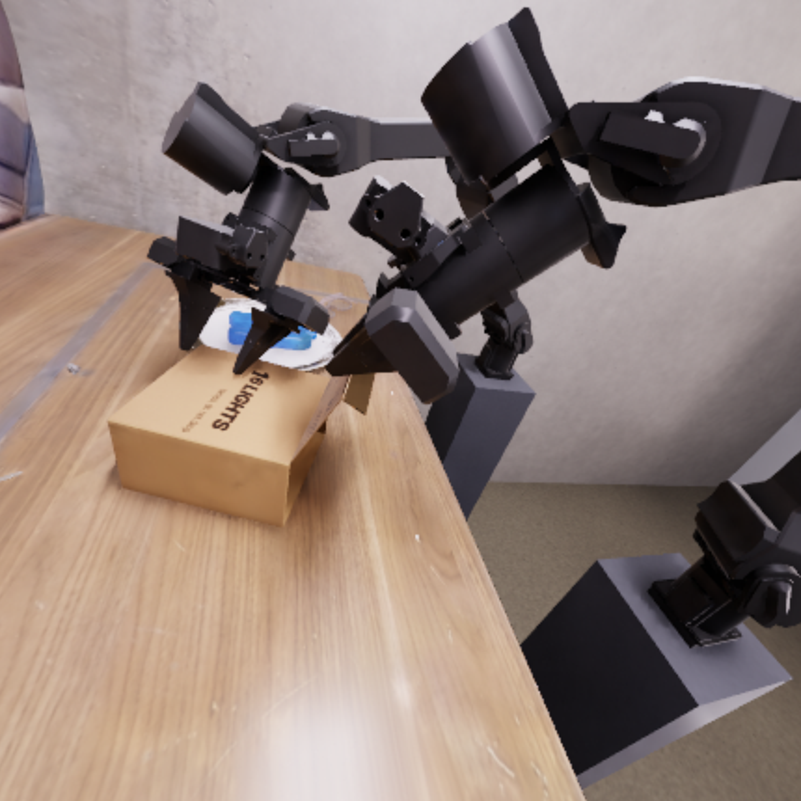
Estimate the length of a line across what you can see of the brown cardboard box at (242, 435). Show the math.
Real size ≈ 20.8 cm
Endpoints: (111, 414), (318, 448)
Size in the image = √((318 − 111)² + (448 − 414)²) = 210 px
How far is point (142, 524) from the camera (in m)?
0.331
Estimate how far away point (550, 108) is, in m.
0.214
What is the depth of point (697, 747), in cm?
111.2
